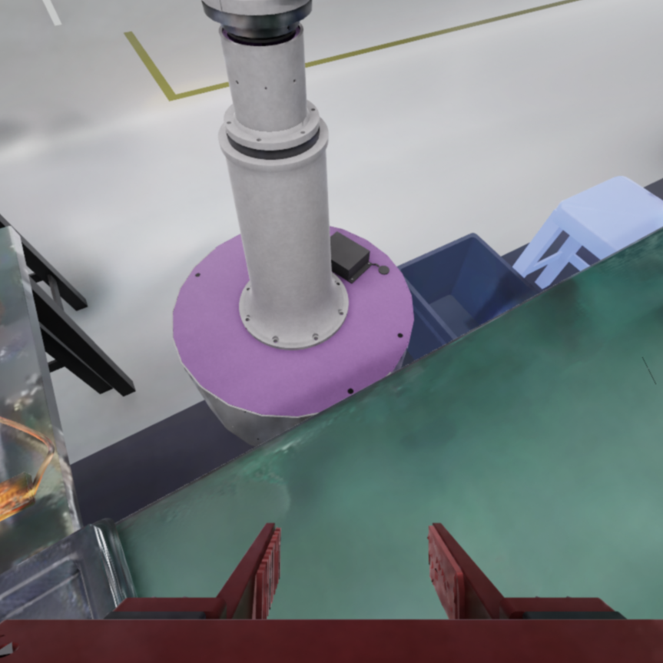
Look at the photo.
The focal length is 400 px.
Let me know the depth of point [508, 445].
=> approx. 31.7 cm
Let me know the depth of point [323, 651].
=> approx. 7.6 cm
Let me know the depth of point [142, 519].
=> approx. 28.8 cm
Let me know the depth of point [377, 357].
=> approx. 85.4 cm
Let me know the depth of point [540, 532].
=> approx. 28.3 cm
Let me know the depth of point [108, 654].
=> approx. 7.6 cm
